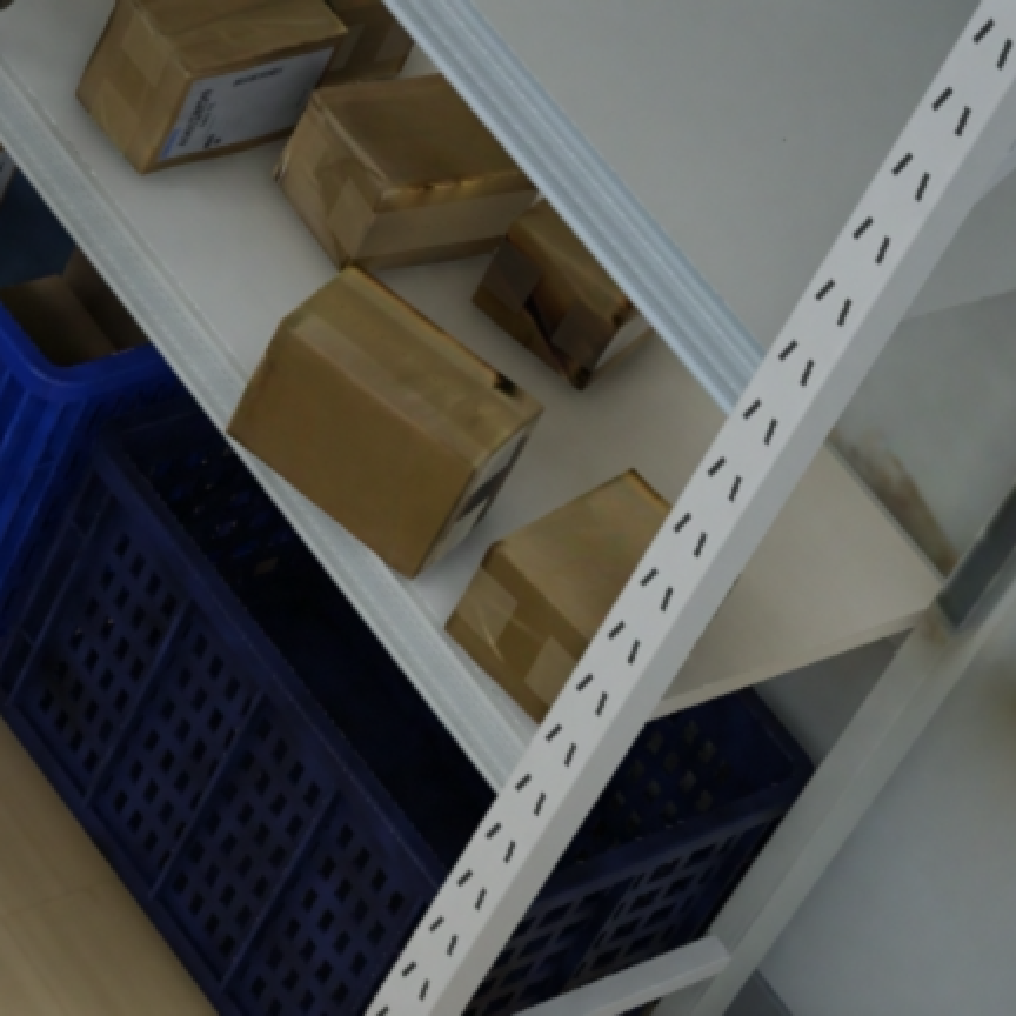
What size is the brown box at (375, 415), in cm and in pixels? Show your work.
Real span: about 18.3 cm
Endpoints: (273, 338), (491, 503)
Apparent span = sqrt((491 - 273)^2 + (503 - 338)^2) = 273 px
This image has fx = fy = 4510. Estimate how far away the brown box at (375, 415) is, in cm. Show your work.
Depth = focal length * real span / apparent span = 4510 * 18.3 / 273 = 302.3 cm
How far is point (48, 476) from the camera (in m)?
3.248
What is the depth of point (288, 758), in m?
3.137
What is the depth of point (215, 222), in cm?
307.2
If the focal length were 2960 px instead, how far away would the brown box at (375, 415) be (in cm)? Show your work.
Depth = focal length * real span / apparent span = 2960 * 18.3 / 273 = 198.4 cm
